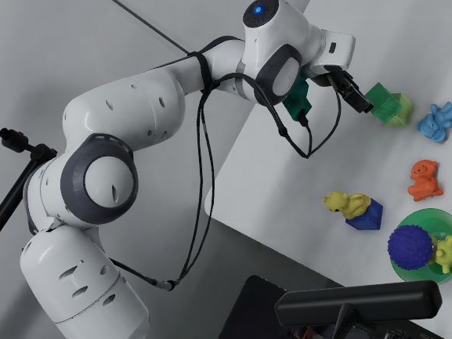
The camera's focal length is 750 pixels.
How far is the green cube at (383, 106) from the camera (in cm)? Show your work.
Real span ~ 7.4 cm
Edges: (369, 90), (393, 116)
Span in the image = sqrt((393 - 369)**2 + (116 - 90)**2) = 35 px
Depth = focal length * real span / span in the image = 750 * 7.4 / 35 = 158.6 cm
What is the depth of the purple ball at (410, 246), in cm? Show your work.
Real span ~ 8.2 cm
Edges: (410, 225), (410, 270)
Span in the image = 270 - 225 = 45 px
Depth = focal length * real span / span in the image = 750 * 8.2 / 45 = 136.7 cm
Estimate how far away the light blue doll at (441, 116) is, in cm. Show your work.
Real span ~ 8.6 cm
Edges: (426, 137), (451, 104)
Span in the image = sqrt((451 - 426)**2 + (137 - 104)**2) = 41 px
Depth = focal length * real span / span in the image = 750 * 8.6 / 41 = 157.3 cm
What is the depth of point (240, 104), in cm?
190.9
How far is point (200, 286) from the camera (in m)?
1.984
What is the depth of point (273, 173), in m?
1.810
